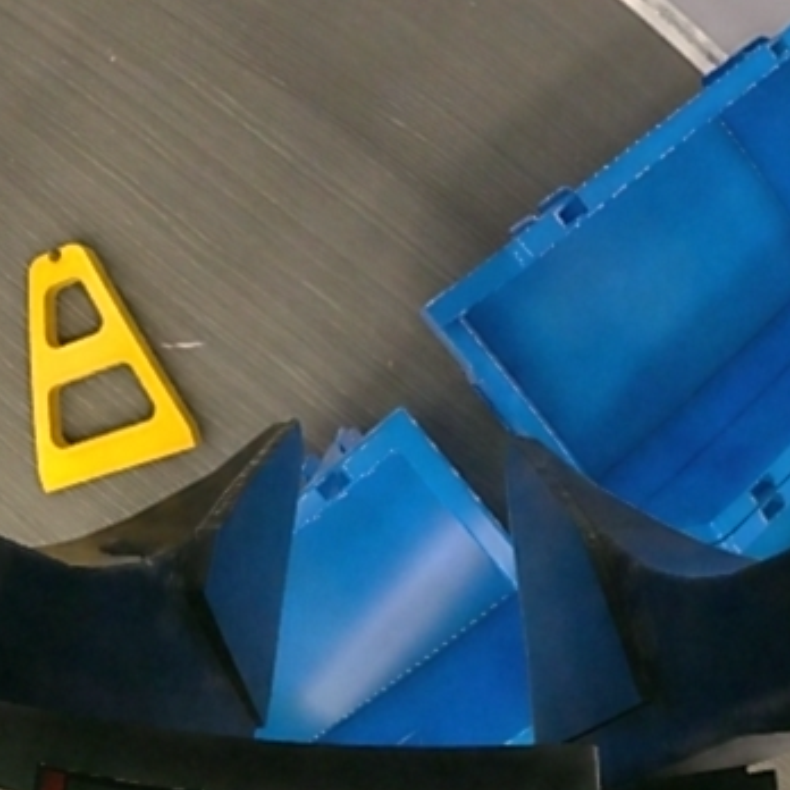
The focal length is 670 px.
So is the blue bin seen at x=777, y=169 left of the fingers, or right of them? right
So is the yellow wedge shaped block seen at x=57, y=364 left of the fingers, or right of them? left
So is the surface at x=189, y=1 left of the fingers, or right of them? left
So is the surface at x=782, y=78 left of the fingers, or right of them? right
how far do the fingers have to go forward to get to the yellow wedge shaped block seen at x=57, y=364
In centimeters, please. 12.6 cm
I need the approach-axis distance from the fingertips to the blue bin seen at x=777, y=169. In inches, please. 9.1 in
